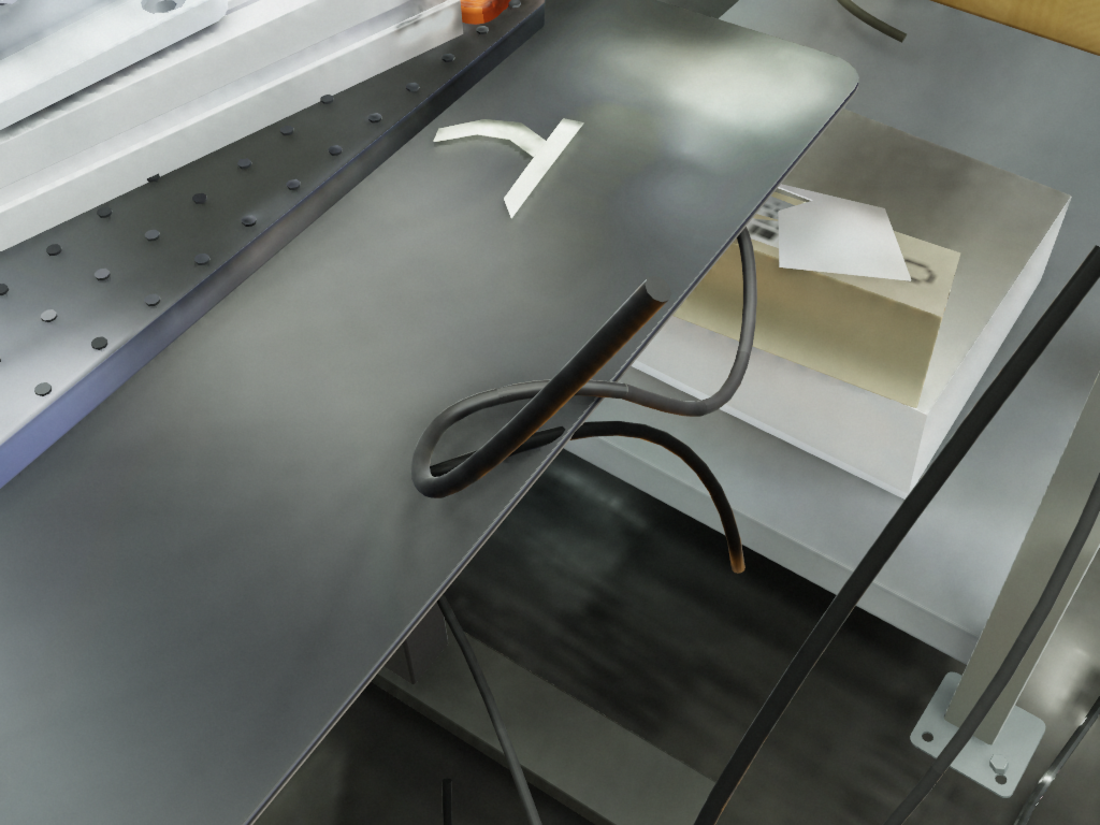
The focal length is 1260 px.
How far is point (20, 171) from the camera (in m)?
0.45
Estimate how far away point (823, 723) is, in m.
1.13
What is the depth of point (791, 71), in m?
0.55
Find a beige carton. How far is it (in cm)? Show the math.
Location: (825, 312)
Edges: (816, 371), (863, 204)
Size in pixels = sqrt((863 - 816)^2 + (371 - 204)^2) = 173 px
True size ≈ 14.8 cm
Depth = focal length * true size / size in pixels = 1260 * 14.8 / 173 = 107.8 cm
